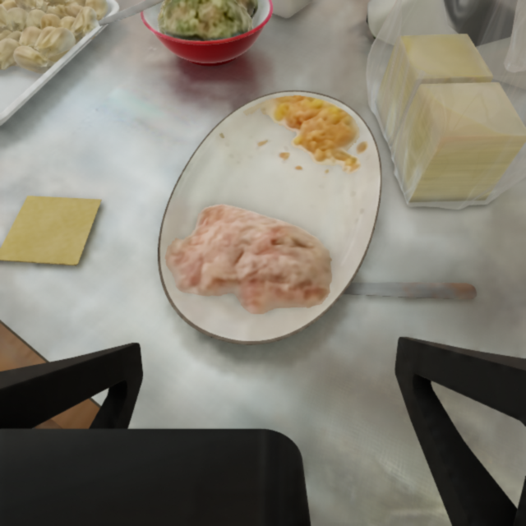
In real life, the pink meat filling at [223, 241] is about 14.7 cm long.
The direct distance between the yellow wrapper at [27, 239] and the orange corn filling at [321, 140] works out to 32.4 cm.
